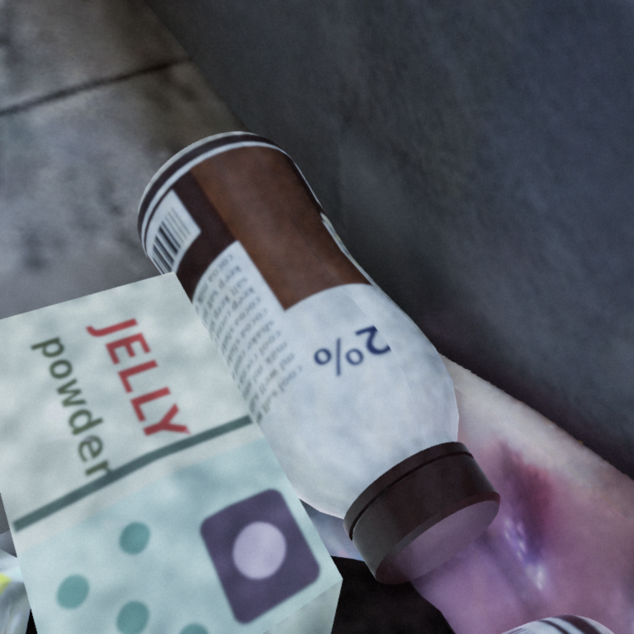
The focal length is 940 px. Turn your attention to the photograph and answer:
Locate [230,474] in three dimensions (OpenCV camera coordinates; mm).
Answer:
(-20, 37, 222)

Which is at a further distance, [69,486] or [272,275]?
[272,275]

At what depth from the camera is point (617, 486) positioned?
226mm

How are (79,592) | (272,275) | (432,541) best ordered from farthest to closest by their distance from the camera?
1. (272,275)
2. (432,541)
3. (79,592)

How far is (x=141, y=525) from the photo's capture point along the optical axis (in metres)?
0.212

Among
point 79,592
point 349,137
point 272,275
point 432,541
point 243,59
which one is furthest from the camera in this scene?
point 243,59

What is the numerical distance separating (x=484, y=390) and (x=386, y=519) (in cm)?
5.9

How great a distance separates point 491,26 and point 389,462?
0.346 ft

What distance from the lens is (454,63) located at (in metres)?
0.233

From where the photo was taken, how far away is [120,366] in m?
0.240

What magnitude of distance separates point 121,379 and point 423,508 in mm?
82

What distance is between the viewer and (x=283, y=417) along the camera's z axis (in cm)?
23.4

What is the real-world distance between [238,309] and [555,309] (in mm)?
83

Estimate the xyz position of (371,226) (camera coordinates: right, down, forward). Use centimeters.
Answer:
(1.8, -3.0, 30.7)

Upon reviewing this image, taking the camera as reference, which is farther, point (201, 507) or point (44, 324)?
point (44, 324)

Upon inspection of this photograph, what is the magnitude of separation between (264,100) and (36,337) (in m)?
0.137

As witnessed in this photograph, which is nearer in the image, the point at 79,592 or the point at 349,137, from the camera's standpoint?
the point at 79,592

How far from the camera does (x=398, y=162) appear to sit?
0.904 ft

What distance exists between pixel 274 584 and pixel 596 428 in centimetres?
9.5

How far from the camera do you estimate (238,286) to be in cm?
25.4

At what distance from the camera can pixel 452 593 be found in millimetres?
255

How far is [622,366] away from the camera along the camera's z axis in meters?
0.224

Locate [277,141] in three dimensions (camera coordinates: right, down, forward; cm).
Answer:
(-1.4, -6.4, 34.2)
